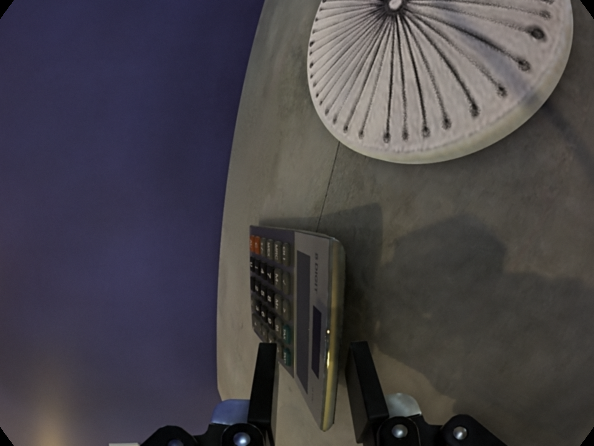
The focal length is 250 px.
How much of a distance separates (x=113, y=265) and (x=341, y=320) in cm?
37.7

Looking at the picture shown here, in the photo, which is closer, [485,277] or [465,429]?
[465,429]

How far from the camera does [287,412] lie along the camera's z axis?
18.7cm

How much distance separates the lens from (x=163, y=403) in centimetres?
48.2

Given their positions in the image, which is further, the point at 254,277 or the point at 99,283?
the point at 99,283

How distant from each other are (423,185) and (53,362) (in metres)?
0.688

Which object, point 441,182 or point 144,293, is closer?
point 441,182

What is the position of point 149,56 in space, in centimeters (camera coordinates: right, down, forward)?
(-18.9, -21.3, 22.8)

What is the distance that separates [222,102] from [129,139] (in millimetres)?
136

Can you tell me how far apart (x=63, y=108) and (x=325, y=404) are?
404mm

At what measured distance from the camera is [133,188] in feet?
0.951

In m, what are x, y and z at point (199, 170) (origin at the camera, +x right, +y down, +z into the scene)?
(-0.139, -0.074, 0.329)

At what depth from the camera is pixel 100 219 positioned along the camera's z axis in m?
0.278

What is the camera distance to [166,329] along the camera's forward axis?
403 mm

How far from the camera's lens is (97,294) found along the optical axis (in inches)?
12.20

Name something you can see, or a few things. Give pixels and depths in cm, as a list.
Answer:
- gray calculator (305, 269): 12.1 cm

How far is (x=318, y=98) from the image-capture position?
0.287 ft

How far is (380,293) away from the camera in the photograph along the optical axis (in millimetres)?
104
